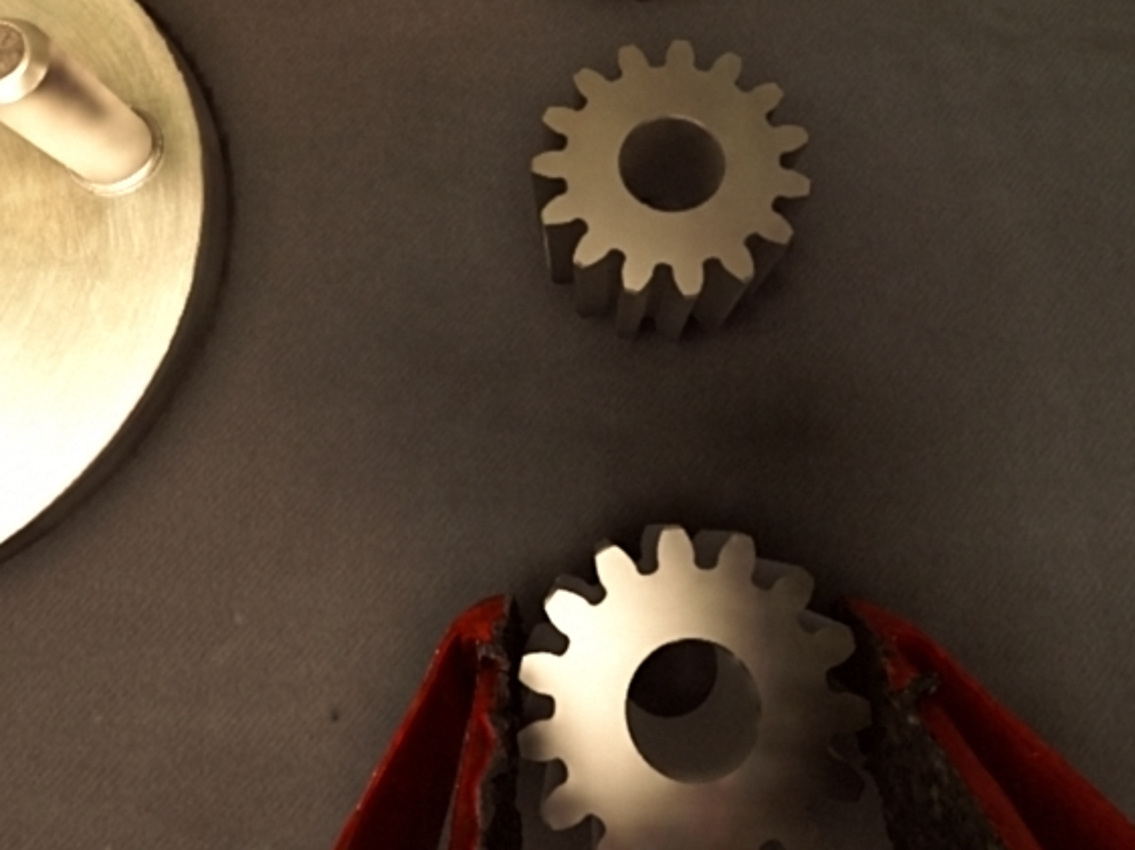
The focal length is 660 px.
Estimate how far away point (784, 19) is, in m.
0.131
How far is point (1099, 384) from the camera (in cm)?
11.7
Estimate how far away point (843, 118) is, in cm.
12.7
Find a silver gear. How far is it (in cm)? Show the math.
Pixel: (596, 150)
Opposite edges: (535, 198), (811, 185)
Size in the image = sqrt((811 - 535)**2 + (198 - 185)**2) = 276 px
Real size ~ 4.2 cm
Depth = focal length * real size / size in the image = 660 * 4.2 / 276 = 10.0 cm
